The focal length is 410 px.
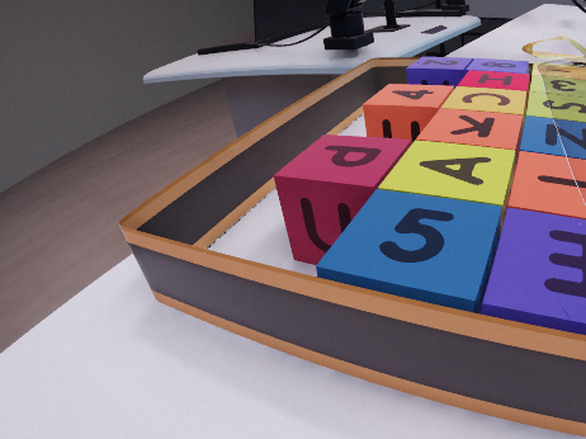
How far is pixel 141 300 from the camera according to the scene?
212mm

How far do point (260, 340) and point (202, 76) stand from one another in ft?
2.918

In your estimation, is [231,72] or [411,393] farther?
[231,72]

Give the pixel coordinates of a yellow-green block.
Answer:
(477,182)

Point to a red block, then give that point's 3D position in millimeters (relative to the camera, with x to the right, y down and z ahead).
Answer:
[485,76], at (141, -107, 270)

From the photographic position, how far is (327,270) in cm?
12.4

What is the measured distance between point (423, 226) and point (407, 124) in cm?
13.1

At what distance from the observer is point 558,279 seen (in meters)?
0.097

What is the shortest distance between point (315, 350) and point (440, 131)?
0.124 meters

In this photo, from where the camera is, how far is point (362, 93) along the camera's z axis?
0.379 metres

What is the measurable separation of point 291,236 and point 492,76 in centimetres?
19.8

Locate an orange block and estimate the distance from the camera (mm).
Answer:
[488, 126], 192 mm

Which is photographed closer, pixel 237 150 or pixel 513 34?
pixel 237 150

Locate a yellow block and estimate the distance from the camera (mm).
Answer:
[459,97], 237 mm

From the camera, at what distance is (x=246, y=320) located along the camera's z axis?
6.38 inches

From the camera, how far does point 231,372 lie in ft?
0.524

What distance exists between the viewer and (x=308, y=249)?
20.1 centimetres

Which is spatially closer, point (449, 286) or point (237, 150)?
point (449, 286)

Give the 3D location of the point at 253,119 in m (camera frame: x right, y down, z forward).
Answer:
(-0.122, -0.303, 1.227)

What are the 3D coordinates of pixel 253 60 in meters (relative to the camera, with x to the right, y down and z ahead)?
(-0.088, -0.344, 0.846)

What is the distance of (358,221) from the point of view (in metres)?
0.141
